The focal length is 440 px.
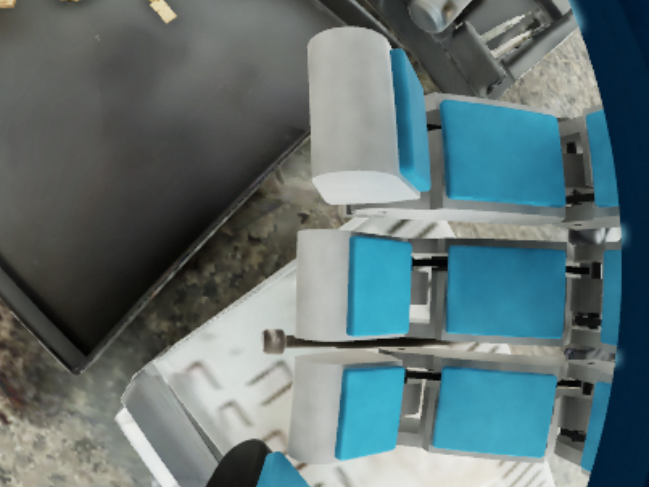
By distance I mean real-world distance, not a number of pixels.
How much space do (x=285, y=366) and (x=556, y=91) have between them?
0.28 m

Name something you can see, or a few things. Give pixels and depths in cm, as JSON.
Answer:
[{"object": "black tray", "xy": [28, 171], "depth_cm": 16.8}]

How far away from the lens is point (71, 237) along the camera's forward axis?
171 millimetres

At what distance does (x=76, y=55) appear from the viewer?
180 mm

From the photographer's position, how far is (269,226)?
203 mm

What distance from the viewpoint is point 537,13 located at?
26.5 cm

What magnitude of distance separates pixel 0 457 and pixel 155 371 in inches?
4.59

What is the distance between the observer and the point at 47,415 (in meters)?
0.16

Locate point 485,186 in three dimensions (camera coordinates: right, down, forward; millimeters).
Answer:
(35, -13, 90)

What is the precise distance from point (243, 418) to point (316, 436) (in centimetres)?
5.4

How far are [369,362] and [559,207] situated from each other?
0.06m

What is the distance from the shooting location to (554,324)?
0.323ft

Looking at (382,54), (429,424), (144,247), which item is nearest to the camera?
(382,54)

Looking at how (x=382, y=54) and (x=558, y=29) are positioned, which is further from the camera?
(x=558, y=29)

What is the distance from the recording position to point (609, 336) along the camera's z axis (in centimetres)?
8.8

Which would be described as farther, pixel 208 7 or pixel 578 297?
pixel 208 7

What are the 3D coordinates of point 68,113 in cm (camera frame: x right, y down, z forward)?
(-11.8, -6.6, 17.7)

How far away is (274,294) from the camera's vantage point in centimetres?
14.7
